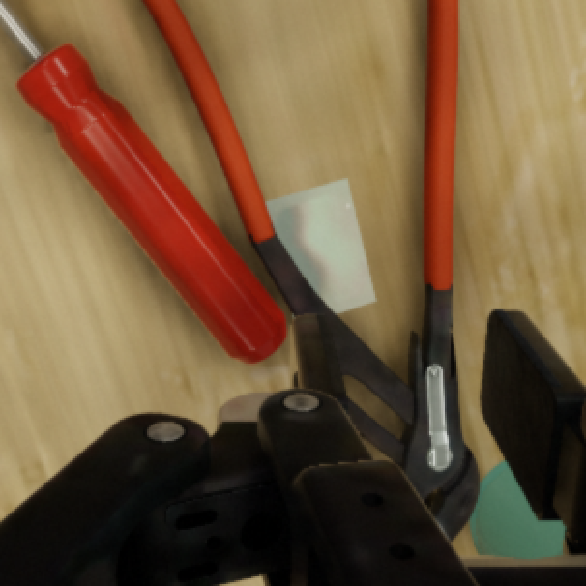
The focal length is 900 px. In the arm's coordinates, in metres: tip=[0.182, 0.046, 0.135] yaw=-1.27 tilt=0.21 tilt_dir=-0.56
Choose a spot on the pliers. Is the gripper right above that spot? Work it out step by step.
Pliers: pixel (432, 393)
Spot straight below the gripper: (260, 238)
Gap right in the image ≈ 0.066 m
Gap up in the image ≈ -0.060 m
Image right, in the arm's axes = (cos(yaw), sin(yaw)) = (cos(-1.27), sin(-1.27)) = (0.296, -0.955)
Image up, in the arm's axes = (-sin(yaw), cos(yaw)) = (0.955, 0.296)
Move = gap right · image right + gap up · image up = 0.066 · (0.296, -0.955) + (-0.060) · (0.955, 0.296) = (-0.038, -0.081) m
Target = tip + move = (0.182, 0.046) + (-0.038, -0.081) = (0.144, -0.035) m
Length of the move = √((-0.038)² + (-0.081)²) = 0.089 m
Lined up (within 0.02 m)? 0.089 ≥ 0.02, so no
